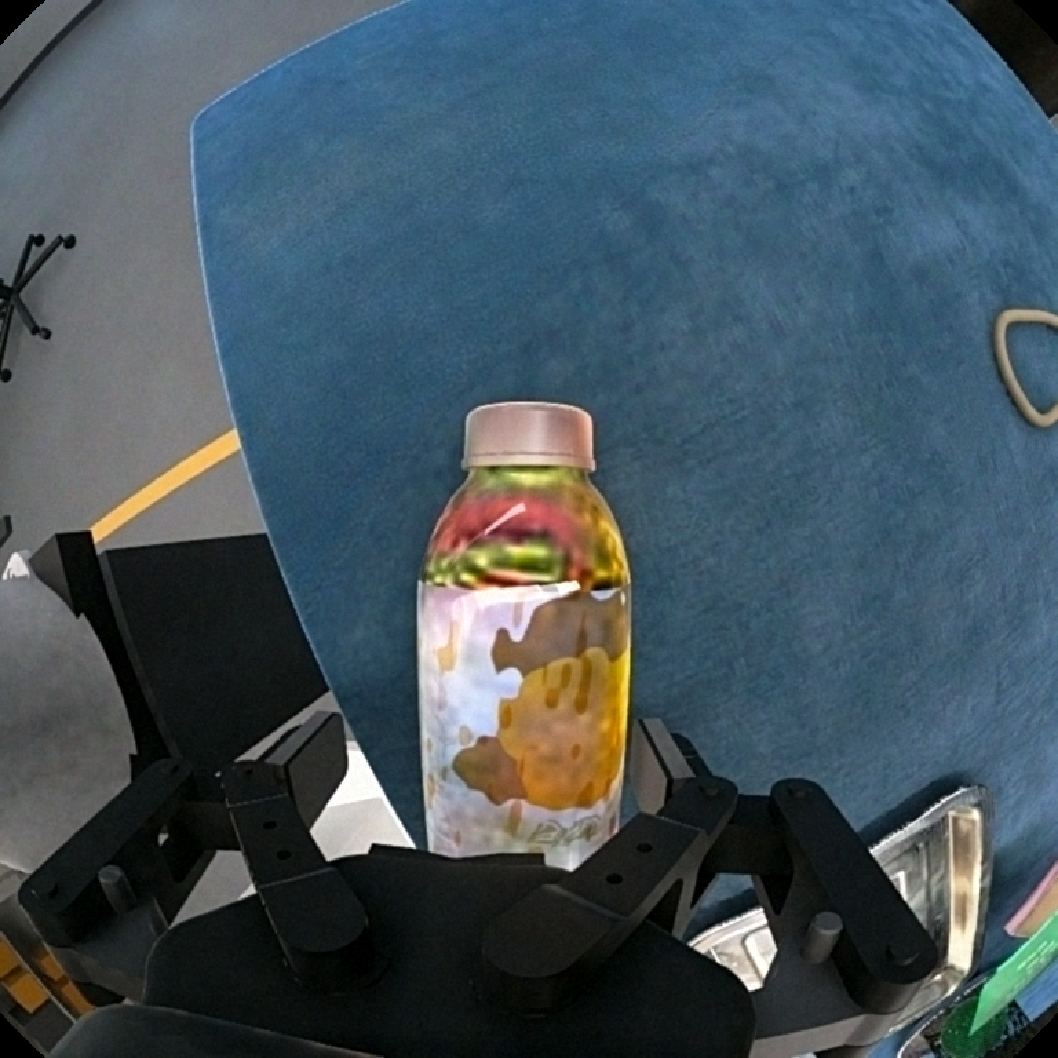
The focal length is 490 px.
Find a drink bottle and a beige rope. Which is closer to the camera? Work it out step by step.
Drink bottle: pixel (521, 616), depth ≈ 11.5 cm
Beige rope: pixel (1049, 418), depth ≈ 13.8 cm
Depths: 11.5 < 13.8
Closer to the camera: drink bottle
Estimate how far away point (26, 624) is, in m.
0.150
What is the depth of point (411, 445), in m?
0.177
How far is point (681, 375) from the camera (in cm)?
16.5
